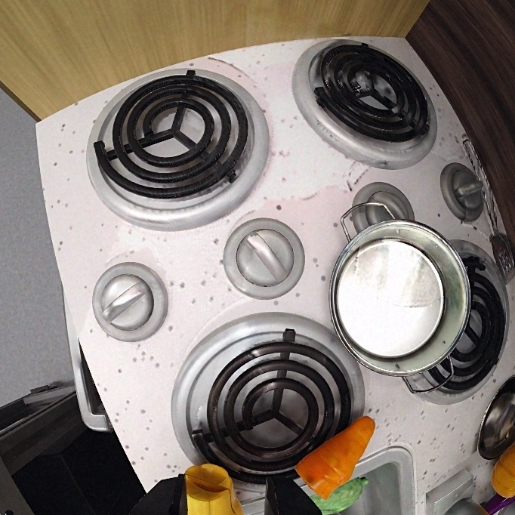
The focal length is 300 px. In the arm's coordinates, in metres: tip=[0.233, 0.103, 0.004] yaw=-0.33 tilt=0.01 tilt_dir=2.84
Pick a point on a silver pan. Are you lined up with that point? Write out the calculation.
Silver pan: pixel (380, 311)
Spot straight below the gripper: (226, 436)
Gap right in the image ~ 0.107 m
Gap up in the image ~ 0.083 m
Image right, in the arm's axes = (cos(yaw), sin(yaw)) = (cos(-0.33), sin(-0.33)) = (0.946, -0.324)
Image up, in the arm's axes = (-sin(yaw), cos(yaw)) = (0.324, 0.946)
Move = gap right * image right + gap up * image up = 0.107 * (0.946, -0.324) + 0.083 * (0.324, 0.946) = (0.128, 0.044) m
Goal = tip + move = (0.233, 0.103) + (0.128, 0.044) = (0.361, 0.147) m
Length of the move = sqrt(0.128**2 + 0.044**2) = 0.135 m
Lined up (within 0.02 m)? 0.135 >= 0.02, so no
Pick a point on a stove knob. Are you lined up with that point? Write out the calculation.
Stove knob: pixel (117, 306)
Spot straight below the gripper: (226, 436)
Gap right in the image ~ -0.067 m
Gap up in the image ~ 0.088 m
Image right, in the arm's axes = (cos(yaw), sin(yaw)) = (cos(-0.33), sin(-0.33)) = (0.946, -0.324)
Image up, in the arm's axes = (-sin(yaw), cos(yaw)) = (0.324, 0.946)
Move = gap right * image right + gap up * image up = -0.067 * (0.946, -0.324) + 0.088 * (0.324, 0.946) = (-0.035, 0.105) m
Goal = tip + move = (0.233, 0.103) + (-0.035, 0.105) = (0.198, 0.208) m
Length of the move = sqrt((-0.035)**2 + 0.105**2) = 0.111 m
Lined up (within 0.02 m)? 0.111 >= 0.02, so no
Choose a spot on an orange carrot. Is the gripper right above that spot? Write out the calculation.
Orange carrot: pixel (321, 466)
Spot straight below the gripper: (226, 436)
Gap right in the image ~ 0.058 m
Gap up in the image ~ -0.009 m
Image right, in the arm's axes = (cos(yaw), sin(yaw)) = (cos(-0.33), sin(-0.33)) = (0.946, -0.324)
Image up, in the arm's axes = (-sin(yaw), cos(yaw)) = (0.324, 0.946)
Move = gap right * image right + gap up * image up = 0.058 * (0.946, -0.324) + (-0.009) * (0.324, 0.946) = (0.052, -0.027) m
Goal = tip + move = (0.233, 0.103) + (0.052, -0.027) = (0.285, 0.076) m
Length of the move = sqrt(0.052**2 + (-0.027)**2) = 0.059 m
Lined up (within 0.02 m)? 0.059 >= 0.02, so no
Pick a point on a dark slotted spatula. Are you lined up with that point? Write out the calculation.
Dark slotted spatula: pixel (497, 247)
Spot straight below the gripper: (226, 436)
Gap right in the image ~ 0.254 m
Gap up in the image ~ 0.137 m
Image right, in the arm's axes = (cos(yaw), sin(yaw)) = (cos(-0.33), sin(-0.33)) = (0.946, -0.324)
Image up, in the arm's axes = (-sin(yaw), cos(yaw)) = (0.324, 0.946)
Move = gap right * image right + gap up * image up = 0.254 * (0.946, -0.324) + 0.137 * (0.324, 0.946) = (0.285, 0.047) m
Goal = tip + move = (0.233, 0.103) + (0.285, 0.047) = (0.518, 0.150) m
Length of the move = sqrt(0.285**2 + 0.047**2) = 0.289 m
Lined up (within 0.02 m)? 0.289 >= 0.02, so no
